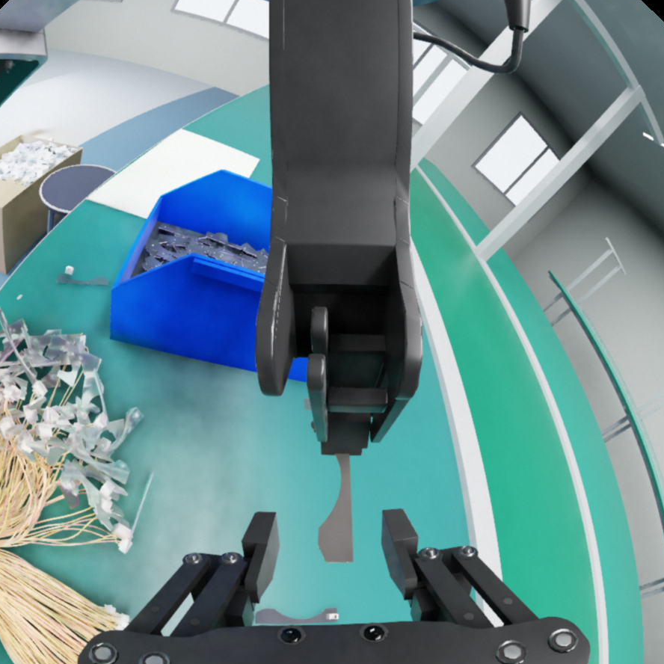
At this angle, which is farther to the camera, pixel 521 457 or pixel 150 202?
pixel 521 457

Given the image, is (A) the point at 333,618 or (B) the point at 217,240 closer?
(A) the point at 333,618

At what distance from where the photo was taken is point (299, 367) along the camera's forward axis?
0.838 ft

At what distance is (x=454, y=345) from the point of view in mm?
472

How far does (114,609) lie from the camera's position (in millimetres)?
95

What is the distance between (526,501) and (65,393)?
19.99 inches

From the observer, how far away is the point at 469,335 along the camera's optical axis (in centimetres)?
53.1

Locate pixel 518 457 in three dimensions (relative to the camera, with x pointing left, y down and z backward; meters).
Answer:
(-0.272, 0.178, -0.393)

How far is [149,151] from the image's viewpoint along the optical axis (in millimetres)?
367

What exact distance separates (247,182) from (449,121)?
65.4 cm

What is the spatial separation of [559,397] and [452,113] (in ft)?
2.428

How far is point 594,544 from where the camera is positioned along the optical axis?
370 mm

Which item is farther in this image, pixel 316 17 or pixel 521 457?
pixel 521 457

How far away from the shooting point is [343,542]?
0.083 meters

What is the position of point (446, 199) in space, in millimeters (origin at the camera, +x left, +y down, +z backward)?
(-536, -625, -1376)

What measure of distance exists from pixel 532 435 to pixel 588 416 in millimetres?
558

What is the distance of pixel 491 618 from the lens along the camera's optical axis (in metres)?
0.196
